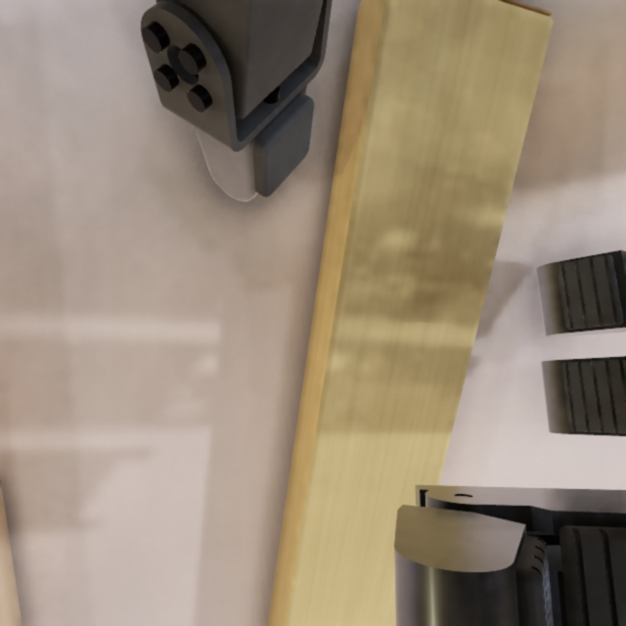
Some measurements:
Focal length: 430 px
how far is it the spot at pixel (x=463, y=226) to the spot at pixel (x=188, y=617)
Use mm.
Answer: 166 millimetres
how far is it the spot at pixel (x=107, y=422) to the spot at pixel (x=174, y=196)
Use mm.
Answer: 71 millimetres
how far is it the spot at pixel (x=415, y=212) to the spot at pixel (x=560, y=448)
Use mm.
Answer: 132 millimetres
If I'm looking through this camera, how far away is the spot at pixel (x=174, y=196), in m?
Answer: 0.117 metres
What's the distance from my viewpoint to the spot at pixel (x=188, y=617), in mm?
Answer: 157 millimetres
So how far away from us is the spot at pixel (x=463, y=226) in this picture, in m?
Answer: 0.116 metres
